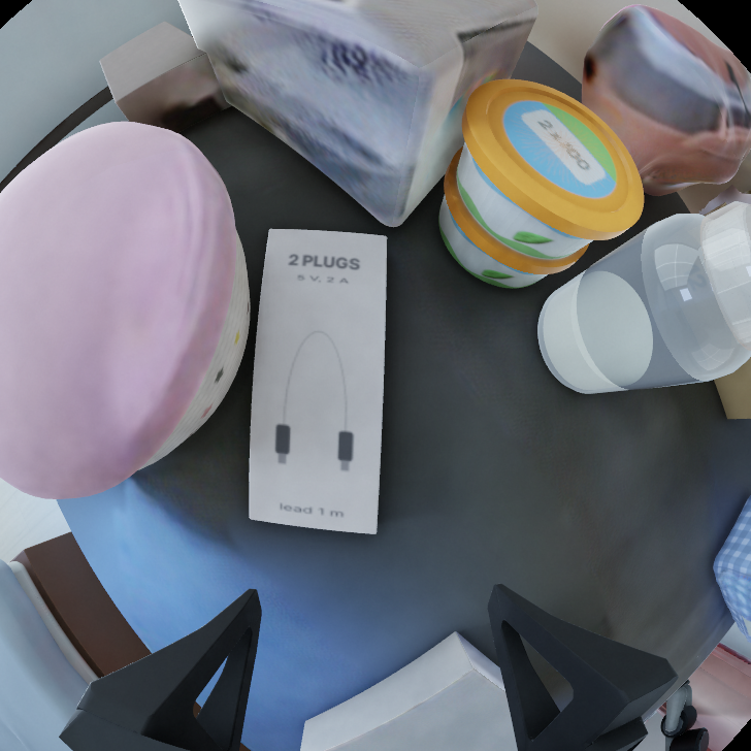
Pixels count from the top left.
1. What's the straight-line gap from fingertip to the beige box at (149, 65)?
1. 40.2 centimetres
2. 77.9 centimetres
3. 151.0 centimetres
1. 40.2 centimetres
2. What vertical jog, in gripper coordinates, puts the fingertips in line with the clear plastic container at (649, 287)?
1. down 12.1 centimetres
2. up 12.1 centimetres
2. up 12.1 centimetres
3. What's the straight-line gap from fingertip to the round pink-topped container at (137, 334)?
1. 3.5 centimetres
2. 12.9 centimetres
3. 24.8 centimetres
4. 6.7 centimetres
2. 12.9 centimetres
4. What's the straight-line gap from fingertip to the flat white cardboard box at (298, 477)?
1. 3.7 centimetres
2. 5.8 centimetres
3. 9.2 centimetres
3. 9.2 centimetres
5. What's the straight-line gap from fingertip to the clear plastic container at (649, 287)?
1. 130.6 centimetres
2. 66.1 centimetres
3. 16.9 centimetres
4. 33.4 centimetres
3. 16.9 centimetres
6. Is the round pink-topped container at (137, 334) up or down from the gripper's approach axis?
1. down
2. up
2. up
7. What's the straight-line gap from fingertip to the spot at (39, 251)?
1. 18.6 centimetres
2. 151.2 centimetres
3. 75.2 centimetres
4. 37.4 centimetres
1. 18.6 centimetres
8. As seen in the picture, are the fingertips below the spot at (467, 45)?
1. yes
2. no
1. yes
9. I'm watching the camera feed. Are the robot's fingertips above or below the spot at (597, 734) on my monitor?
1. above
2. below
1. above
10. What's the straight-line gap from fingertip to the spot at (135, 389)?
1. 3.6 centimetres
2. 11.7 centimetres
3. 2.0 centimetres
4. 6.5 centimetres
2. 11.7 centimetres
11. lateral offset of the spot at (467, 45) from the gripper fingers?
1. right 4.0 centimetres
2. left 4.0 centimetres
1. right 4.0 centimetres
